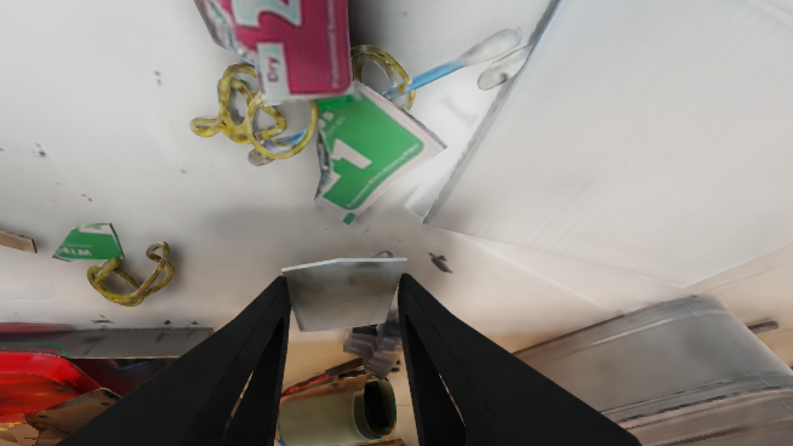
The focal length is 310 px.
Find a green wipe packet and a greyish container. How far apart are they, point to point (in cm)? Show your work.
Green wipe packet: at (369, 141), depth ≈ 9.3 cm
Greyish container: at (623, 348), depth ≈ 15.4 cm
Offset across the image ≈ 15.3 cm
Depth offset = 15.4 - 9.3 = 6.1 cm
Straight-line distance = √(offset across the image² + depth offset²) = √(15.3² + 6.1²) = 16.5 cm
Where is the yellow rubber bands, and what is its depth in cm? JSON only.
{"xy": [141, 293], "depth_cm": 13.2}
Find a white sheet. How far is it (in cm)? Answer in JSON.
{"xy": [689, 146], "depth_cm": 10.0}
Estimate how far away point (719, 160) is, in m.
0.104
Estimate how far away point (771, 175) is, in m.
0.109
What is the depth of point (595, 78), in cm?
8.4
